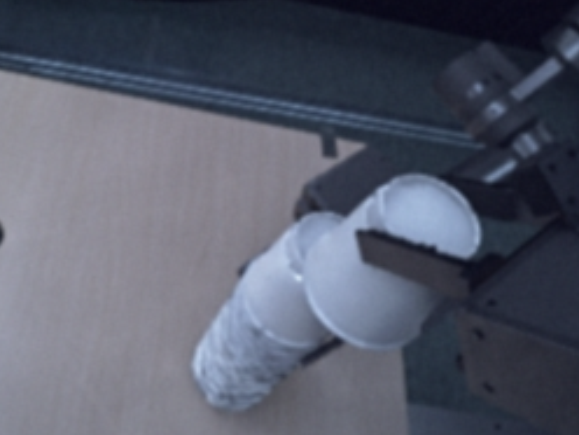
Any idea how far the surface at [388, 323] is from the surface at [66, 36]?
Approximately 172.4cm.
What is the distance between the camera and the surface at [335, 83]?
That's 210.2cm.
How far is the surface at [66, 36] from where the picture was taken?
Roughly 186.9cm.
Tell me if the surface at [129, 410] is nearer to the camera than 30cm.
nope
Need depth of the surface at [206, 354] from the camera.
I'd say 68.3cm.
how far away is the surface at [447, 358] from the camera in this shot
173.5cm.
